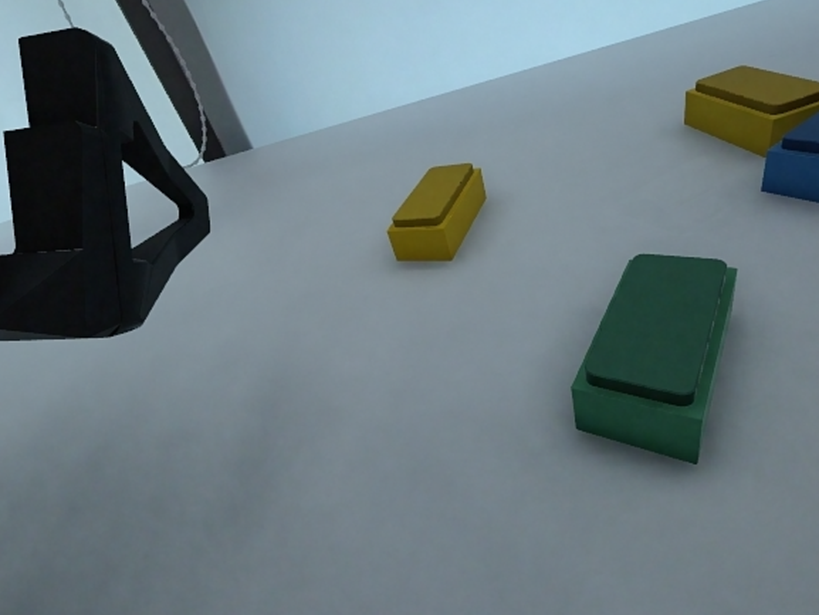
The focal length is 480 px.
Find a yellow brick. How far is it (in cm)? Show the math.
Pixel: (440, 225)
Edge pixels: (407, 196), (468, 230)
Apparent size = sqrt((468 - 407)**2 + (230 - 196)**2) = 70 px
True size ~ 3.7 cm
Distance = focal length * true size / apparent size = 480 * 3.7 / 70 = 25.4 cm
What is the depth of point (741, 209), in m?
0.20
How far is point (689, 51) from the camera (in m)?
0.37
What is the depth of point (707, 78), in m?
0.26
